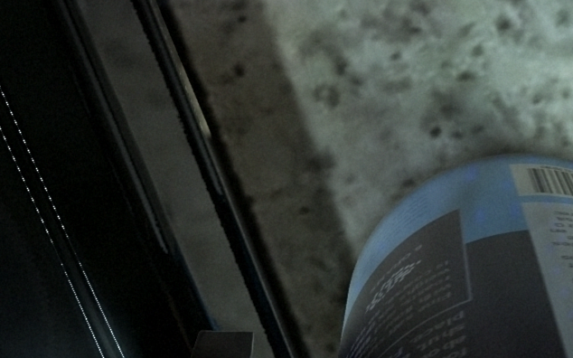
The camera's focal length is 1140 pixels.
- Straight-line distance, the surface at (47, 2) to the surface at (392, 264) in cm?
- 8.2 centimetres
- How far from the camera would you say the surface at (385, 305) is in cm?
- 20.9 centimetres
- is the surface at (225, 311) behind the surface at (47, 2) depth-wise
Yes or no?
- yes
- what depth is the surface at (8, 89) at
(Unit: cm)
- 20.5 centimetres
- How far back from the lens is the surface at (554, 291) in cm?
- 17.7 centimetres
